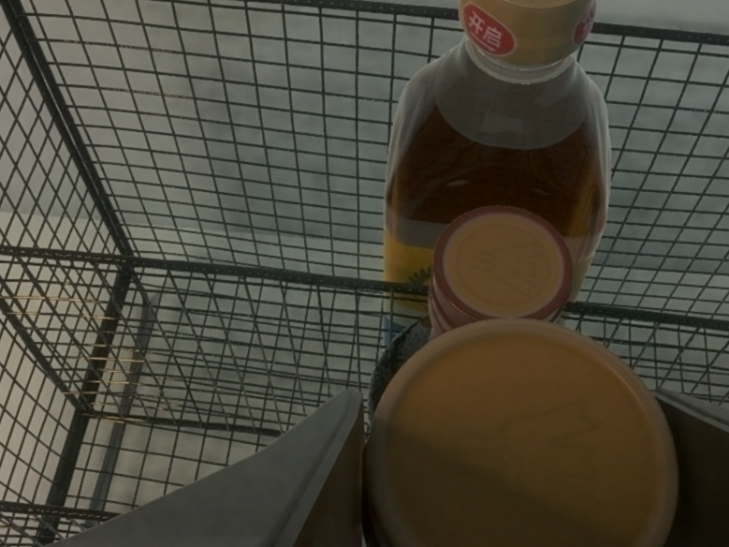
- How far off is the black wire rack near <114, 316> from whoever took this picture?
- 18.4 in
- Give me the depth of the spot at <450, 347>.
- 3.9 in
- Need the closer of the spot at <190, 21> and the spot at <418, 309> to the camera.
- the spot at <418, 309>
